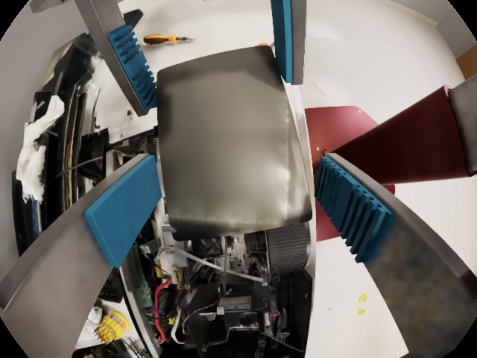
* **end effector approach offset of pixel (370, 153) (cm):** 29.2
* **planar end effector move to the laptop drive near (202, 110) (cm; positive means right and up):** [-1.8, +2.7]
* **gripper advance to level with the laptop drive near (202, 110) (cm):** 2.0
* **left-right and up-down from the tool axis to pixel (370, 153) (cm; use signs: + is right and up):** [+32.4, -7.0]
